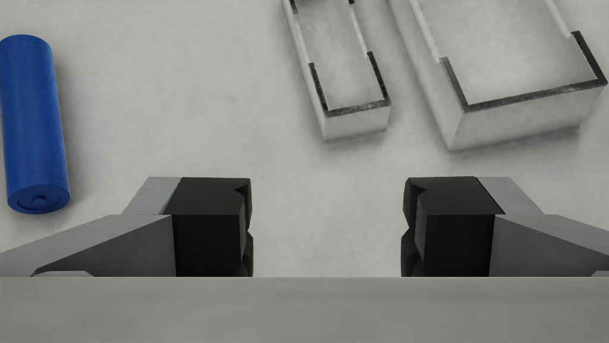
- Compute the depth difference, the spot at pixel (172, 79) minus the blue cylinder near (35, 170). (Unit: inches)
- 1.2 inches.
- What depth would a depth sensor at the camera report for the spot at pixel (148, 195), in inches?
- 3.2 inches.
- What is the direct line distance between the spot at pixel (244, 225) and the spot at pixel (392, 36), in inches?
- 4.9 inches.
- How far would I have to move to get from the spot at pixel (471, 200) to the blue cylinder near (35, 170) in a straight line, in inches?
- 4.5 inches.
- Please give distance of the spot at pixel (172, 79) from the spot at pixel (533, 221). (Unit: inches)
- 5.2 inches.
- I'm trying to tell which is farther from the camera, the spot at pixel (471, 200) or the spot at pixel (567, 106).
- The spot at pixel (567, 106).
